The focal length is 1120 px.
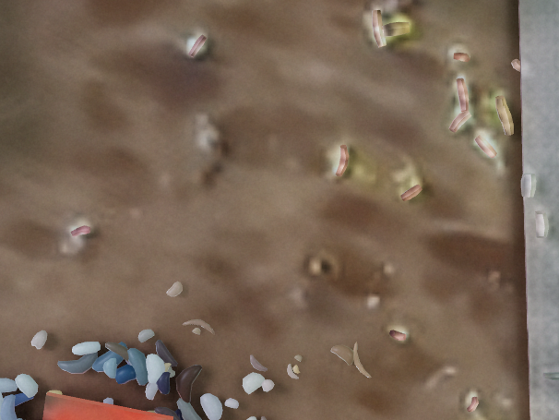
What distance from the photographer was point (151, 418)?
28.5 cm

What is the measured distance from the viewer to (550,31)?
287mm

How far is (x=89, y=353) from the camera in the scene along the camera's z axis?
0.291m

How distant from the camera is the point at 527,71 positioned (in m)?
0.288

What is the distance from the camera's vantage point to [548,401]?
29.7 centimetres

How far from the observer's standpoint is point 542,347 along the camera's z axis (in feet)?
0.968

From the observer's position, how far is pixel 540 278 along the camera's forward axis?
0.293m

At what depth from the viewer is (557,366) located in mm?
296
